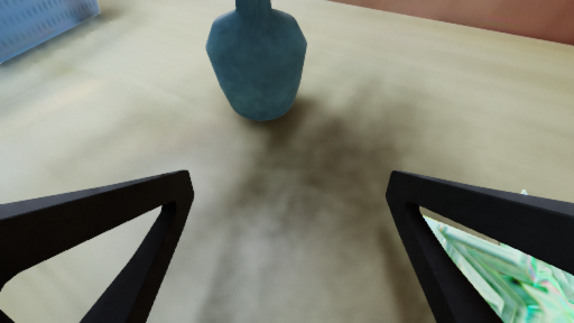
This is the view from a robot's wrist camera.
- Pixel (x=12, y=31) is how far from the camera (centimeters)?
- 24.5 cm
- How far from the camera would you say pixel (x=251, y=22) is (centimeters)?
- 13.9 cm
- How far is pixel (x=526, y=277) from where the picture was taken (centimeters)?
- 10.8 cm
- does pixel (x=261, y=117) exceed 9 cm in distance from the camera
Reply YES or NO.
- YES
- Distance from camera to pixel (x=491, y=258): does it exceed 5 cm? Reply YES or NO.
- YES
